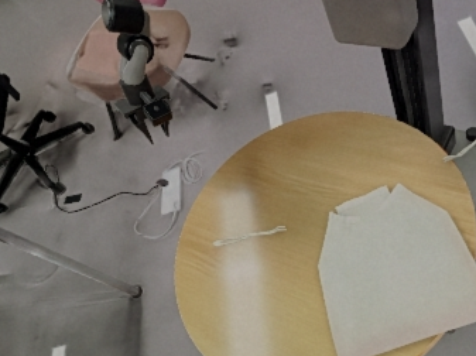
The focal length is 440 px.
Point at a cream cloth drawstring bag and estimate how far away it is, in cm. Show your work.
Location: (399, 250)
Opposite edges: (322, 289), (464, 242)
Apparent span = sqrt((464 - 322)^2 + (289 - 242)^2) = 150 px
Real span: about 25.7 cm
Depth = focal length * real span / apparent span = 440 * 25.7 / 150 = 75.4 cm
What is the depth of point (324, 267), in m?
0.81
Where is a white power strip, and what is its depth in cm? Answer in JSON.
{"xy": [168, 178], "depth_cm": 211.3}
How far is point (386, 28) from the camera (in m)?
0.86
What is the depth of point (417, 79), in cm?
111.3
